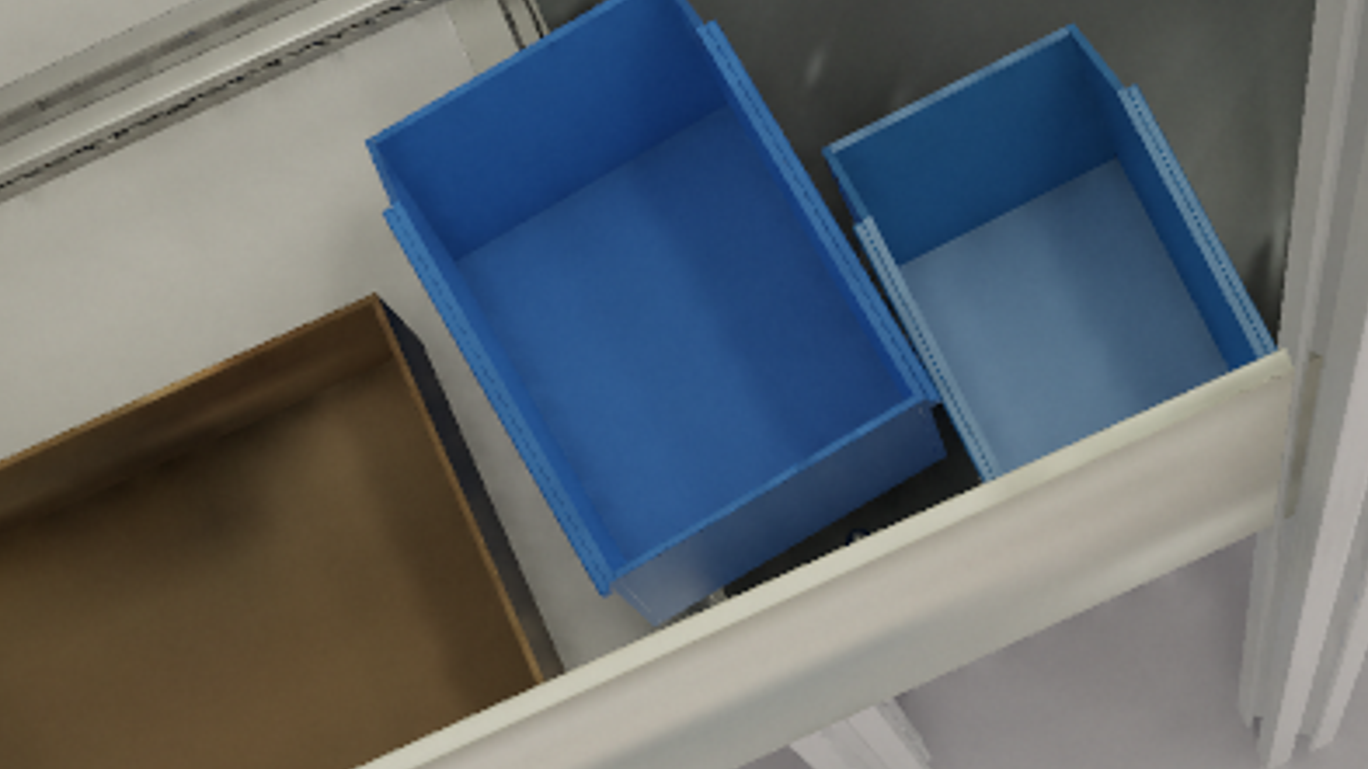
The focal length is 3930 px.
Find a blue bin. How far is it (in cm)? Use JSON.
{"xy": [656, 440], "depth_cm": 137.4}
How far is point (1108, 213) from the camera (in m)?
1.379
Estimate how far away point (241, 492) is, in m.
1.380
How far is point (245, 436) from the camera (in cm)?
138.3
